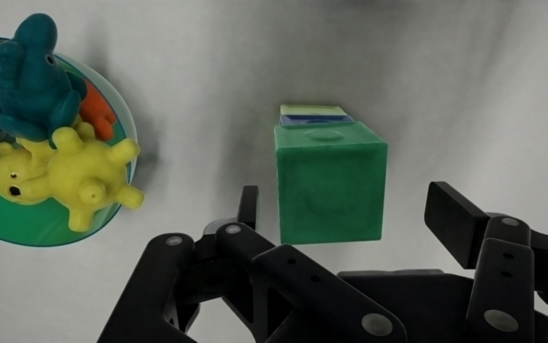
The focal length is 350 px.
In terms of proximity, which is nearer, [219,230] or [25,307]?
[219,230]

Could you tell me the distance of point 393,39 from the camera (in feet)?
0.997

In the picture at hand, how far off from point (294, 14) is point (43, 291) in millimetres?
387

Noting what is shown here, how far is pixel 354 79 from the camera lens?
1.033ft

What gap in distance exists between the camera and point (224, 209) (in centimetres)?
35.7

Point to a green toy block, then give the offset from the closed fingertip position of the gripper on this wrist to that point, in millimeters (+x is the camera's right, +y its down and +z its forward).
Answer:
[337, 171], offset (0, -10, 1)

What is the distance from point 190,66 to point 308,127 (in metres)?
0.149

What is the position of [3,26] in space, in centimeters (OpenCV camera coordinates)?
(-22.4, -12.0, 29.2)

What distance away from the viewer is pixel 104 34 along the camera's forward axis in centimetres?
29.6

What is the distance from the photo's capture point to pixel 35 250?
369mm

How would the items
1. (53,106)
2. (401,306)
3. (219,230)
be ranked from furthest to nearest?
1. (53,106)
2. (219,230)
3. (401,306)

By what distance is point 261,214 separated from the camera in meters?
0.361

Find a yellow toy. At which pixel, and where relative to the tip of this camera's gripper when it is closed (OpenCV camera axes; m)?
(96, 169), offset (-0.144, -0.012, 0.053)

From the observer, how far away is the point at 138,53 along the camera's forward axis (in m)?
0.302

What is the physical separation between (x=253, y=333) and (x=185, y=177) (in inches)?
10.01

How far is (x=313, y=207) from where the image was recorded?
179 mm

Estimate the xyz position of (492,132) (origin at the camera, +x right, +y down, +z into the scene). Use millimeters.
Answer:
(208, -37, 336)

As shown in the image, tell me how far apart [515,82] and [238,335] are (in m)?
0.390

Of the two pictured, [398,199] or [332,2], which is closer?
[332,2]
